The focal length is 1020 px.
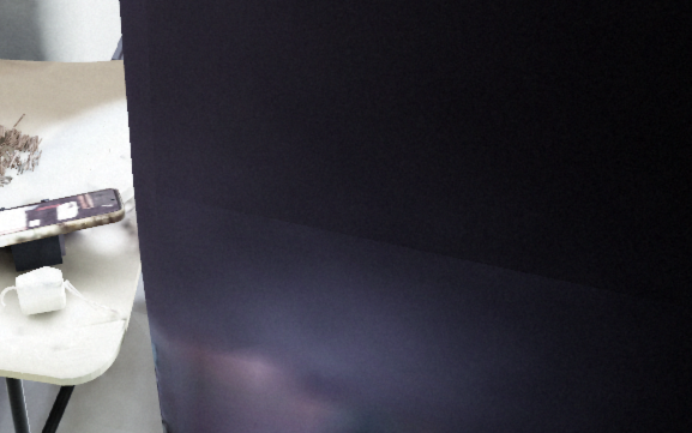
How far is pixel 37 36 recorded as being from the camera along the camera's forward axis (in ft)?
3.820

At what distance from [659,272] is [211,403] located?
381 mm

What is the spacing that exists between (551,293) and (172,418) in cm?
37.2

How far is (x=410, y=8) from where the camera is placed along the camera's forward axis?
19.17 inches

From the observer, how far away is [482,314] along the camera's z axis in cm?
66.0

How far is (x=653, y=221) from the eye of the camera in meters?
0.566

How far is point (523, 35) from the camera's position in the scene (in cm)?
48.7

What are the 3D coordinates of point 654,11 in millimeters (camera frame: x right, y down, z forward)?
(141, -94, 463)

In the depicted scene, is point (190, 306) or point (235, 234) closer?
point (235, 234)

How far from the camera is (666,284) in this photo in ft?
1.984

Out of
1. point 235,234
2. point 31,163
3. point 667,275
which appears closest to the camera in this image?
point 667,275

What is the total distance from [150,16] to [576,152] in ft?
0.767

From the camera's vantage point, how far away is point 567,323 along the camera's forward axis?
650 millimetres

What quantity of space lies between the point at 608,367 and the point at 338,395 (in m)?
0.204

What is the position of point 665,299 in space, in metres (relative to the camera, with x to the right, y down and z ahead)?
(0.192, 0.050, 0.615)

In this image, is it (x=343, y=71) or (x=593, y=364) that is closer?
(x=343, y=71)

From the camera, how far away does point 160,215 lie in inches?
25.35
